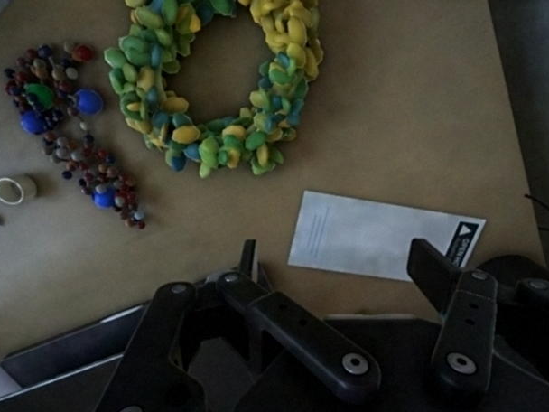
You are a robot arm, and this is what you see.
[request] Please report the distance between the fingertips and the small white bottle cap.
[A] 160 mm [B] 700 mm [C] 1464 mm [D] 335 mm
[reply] D
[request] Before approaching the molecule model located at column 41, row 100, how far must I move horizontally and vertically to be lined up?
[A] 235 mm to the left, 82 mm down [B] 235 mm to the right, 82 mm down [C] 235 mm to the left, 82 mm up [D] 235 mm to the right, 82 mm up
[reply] C
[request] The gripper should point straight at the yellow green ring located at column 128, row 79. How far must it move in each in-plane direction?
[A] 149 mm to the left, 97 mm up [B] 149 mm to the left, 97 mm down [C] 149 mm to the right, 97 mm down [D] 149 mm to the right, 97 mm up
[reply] A
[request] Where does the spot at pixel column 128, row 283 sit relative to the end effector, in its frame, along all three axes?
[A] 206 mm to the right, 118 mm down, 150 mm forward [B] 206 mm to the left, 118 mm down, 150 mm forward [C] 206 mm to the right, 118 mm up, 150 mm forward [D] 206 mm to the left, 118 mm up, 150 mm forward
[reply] B
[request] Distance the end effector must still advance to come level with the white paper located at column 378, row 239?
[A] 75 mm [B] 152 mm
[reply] B
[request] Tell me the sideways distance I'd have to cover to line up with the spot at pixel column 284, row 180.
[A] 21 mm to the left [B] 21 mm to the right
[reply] A
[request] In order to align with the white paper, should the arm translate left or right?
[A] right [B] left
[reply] A
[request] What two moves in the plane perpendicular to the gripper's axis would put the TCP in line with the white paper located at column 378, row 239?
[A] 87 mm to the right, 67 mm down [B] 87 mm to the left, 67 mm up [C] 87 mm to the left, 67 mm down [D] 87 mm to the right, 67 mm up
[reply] A
